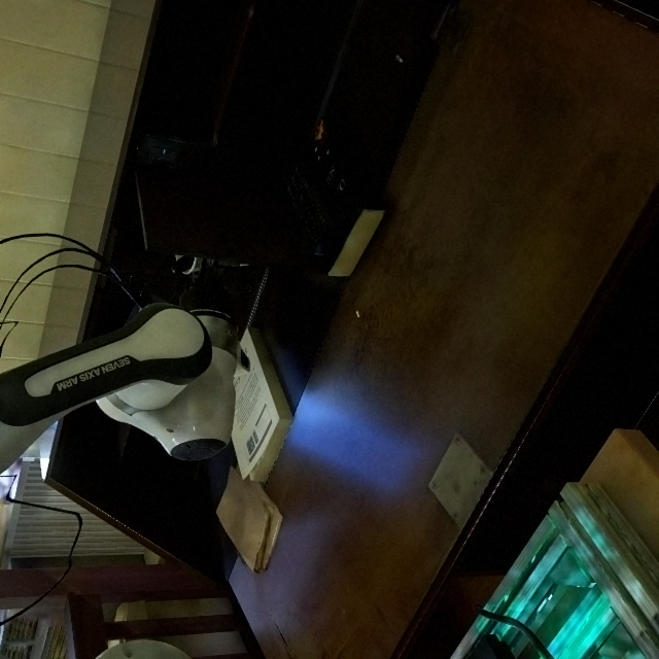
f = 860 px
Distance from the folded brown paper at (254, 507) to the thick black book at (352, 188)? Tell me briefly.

I get 50.5 centimetres.

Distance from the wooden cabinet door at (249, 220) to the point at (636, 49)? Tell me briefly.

I get 59.5 centimetres.

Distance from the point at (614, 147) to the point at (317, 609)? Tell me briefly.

I get 70.0 centimetres.

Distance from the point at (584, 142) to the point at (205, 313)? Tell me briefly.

I get 54.9 centimetres.

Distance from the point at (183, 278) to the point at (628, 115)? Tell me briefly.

I get 73.7 centimetres.

